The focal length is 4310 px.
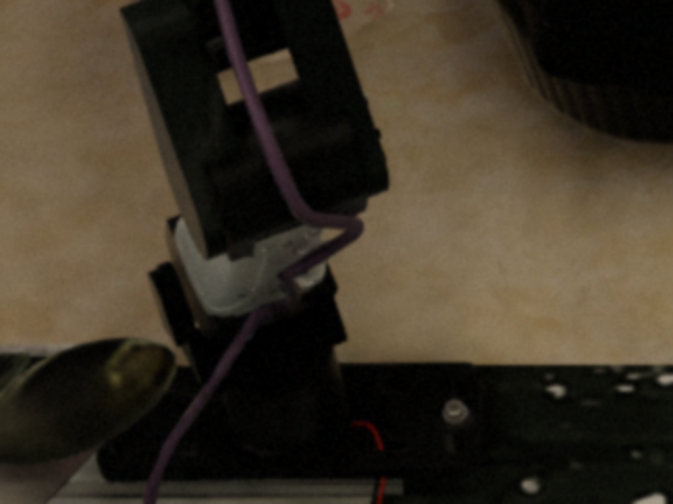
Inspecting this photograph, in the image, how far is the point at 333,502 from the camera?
2267 millimetres

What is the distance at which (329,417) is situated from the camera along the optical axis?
224.4 cm

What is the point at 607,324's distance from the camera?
2319 millimetres

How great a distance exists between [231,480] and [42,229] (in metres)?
0.227

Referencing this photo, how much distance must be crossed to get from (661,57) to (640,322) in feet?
0.516

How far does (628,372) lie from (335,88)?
1.405 ft

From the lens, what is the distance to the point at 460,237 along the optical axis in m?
2.371

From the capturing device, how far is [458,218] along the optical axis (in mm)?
2379

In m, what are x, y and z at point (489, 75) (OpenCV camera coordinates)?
(0.086, -0.100, 2.442)

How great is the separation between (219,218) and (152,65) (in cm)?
7.7

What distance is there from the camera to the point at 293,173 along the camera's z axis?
1.922 meters

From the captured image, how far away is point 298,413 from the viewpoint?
7.305ft

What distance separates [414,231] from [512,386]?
0.127 metres

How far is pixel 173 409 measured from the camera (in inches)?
90.13

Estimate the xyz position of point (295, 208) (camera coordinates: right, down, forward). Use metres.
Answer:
(-0.018, -0.019, 1.904)

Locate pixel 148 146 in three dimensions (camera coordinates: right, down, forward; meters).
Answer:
(-0.106, -0.060, 2.443)

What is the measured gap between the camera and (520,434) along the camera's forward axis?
89.60 inches
